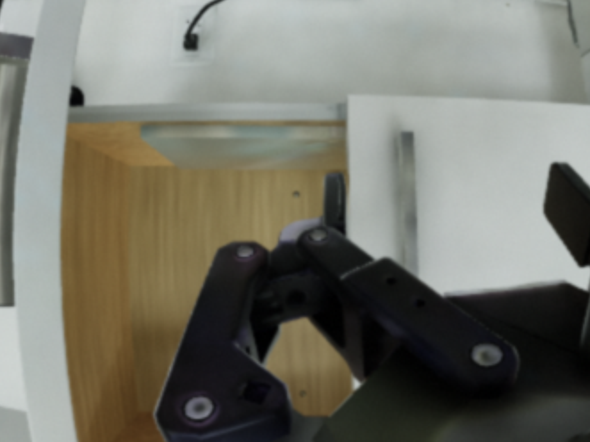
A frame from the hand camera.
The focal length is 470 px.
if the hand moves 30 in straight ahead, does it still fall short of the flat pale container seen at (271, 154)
no
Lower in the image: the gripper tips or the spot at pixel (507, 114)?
the gripper tips
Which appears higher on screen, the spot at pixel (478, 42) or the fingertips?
the spot at pixel (478, 42)
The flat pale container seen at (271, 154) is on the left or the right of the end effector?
left
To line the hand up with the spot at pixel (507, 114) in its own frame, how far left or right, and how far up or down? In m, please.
right 0.133; down 0.071
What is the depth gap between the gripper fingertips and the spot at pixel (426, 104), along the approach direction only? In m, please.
0.294
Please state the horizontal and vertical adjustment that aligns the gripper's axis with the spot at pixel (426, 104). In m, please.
right 0.045; down 0.059
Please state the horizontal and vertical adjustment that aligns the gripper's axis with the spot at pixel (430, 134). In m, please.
right 0.047; down 0.085
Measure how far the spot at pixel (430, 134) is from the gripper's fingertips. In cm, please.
29.4
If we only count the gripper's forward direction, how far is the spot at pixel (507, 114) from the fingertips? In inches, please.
11.7
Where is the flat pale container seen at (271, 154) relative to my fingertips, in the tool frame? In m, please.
left 0.129; down 0.145; forward 0.377
